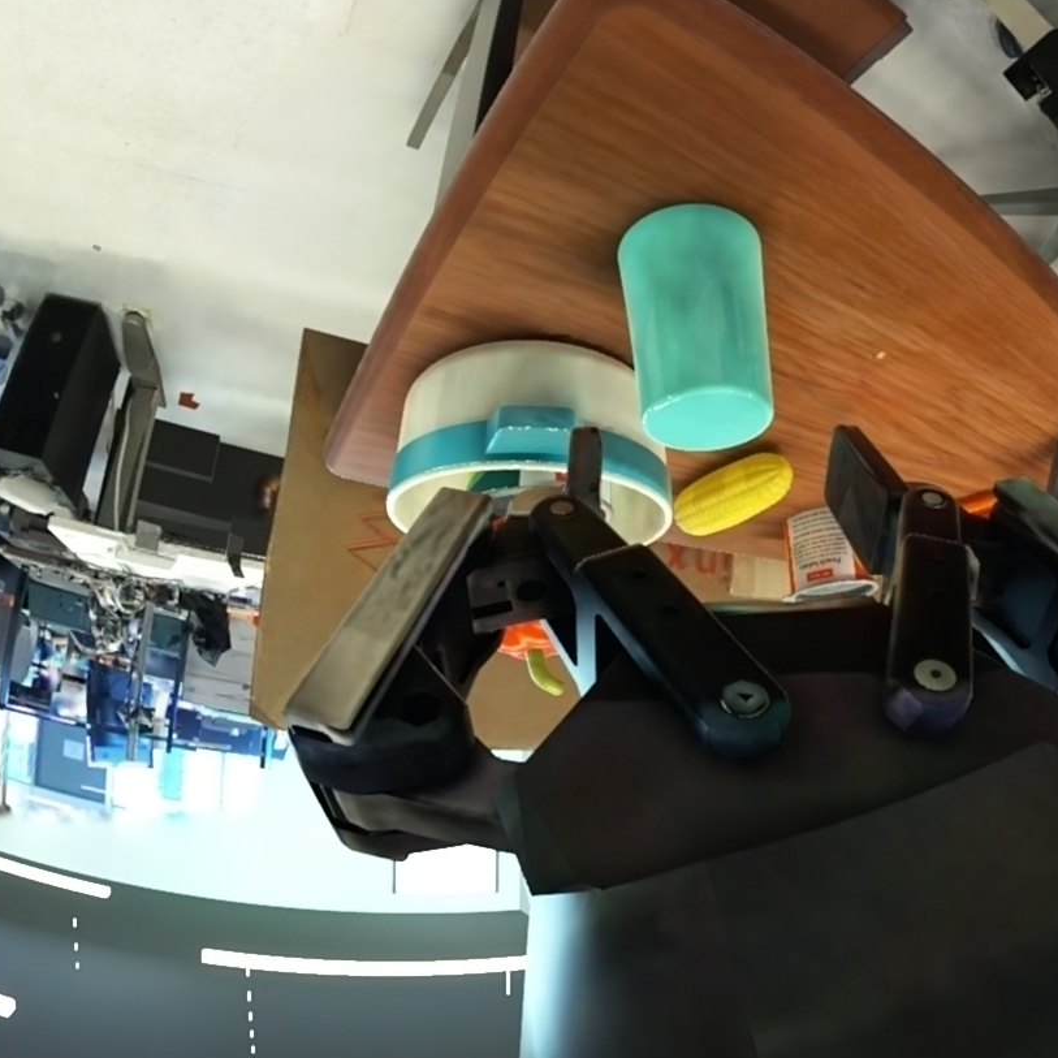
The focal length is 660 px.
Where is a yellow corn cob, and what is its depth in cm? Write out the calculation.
Location: (724, 489)
Opposite edges: (720, 468), (745, 518)
Span in the image = √((745 - 720)² + (518 - 468)²) = 56 px
True span ≈ 3.2 cm
Distance = focal length · true span / span in the image = 660 · 3.2 / 56 = 37.7 cm
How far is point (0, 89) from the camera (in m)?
0.769
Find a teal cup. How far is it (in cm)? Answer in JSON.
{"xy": [704, 345], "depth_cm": 17.9}
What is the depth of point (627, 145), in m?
0.179
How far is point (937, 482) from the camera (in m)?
0.410
